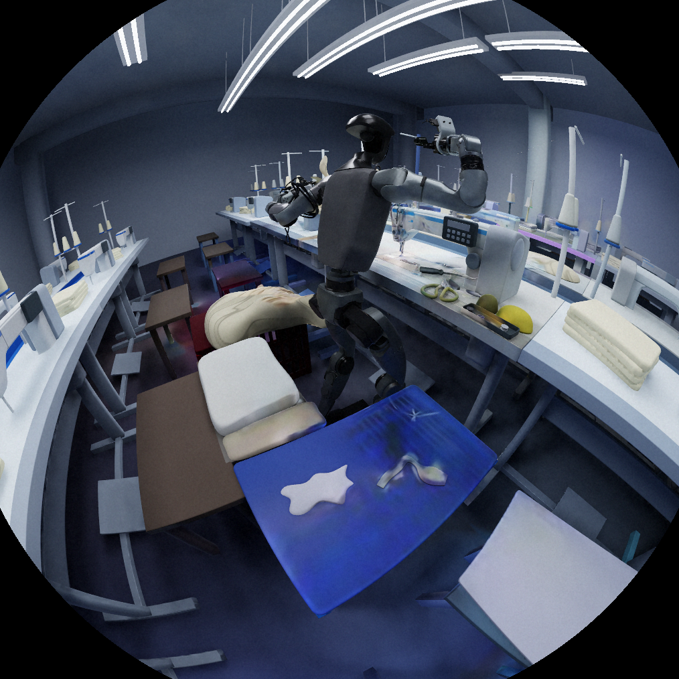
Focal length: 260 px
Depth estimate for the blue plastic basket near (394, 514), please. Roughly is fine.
Roughly 0.50 m.
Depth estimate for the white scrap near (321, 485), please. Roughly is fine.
Roughly 0.57 m.
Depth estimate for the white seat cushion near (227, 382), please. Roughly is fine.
Roughly 0.83 m.
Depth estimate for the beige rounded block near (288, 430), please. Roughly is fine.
Roughly 0.71 m.
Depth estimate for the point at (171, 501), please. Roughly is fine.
Roughly 0.50 m.
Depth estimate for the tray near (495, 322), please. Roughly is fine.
Roughly 0.60 m.
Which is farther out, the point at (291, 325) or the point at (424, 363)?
The point at (424, 363).
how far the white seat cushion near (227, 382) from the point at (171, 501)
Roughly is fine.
Roughly 0.44 m.
